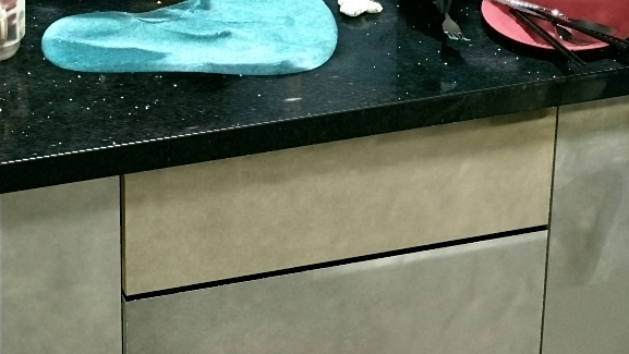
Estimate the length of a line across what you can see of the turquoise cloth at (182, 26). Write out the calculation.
Real span ≈ 38.6 cm
Opposite edges: (49, 26), (336, 26)
Apparent span = 336 - 49 = 287 px
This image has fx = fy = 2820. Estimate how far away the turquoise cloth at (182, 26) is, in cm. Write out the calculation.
Distance from the camera = focal length × real span / apparent span = 2820 × 38.6 / 287 = 379.3 cm
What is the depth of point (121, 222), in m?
3.627
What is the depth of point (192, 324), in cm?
371.8
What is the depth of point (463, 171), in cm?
376.5
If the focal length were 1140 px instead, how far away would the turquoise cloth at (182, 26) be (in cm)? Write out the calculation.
Distance from the camera = focal length × real span / apparent span = 1140 × 38.6 / 287 = 153.3 cm
